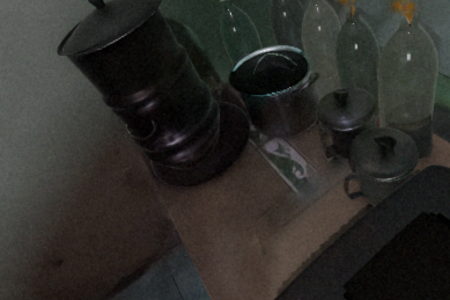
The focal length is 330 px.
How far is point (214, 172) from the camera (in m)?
0.80
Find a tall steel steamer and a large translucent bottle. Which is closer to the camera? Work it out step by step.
Tall steel steamer: at (160, 80), depth: about 65.9 cm
Large translucent bottle: at (407, 60), depth: about 54.1 cm
Depths: 54.1 < 65.9
Closer to the camera: large translucent bottle
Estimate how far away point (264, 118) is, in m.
0.80
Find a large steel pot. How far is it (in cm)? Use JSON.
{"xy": [275, 118], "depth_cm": 78.6}
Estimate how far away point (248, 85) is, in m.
0.76
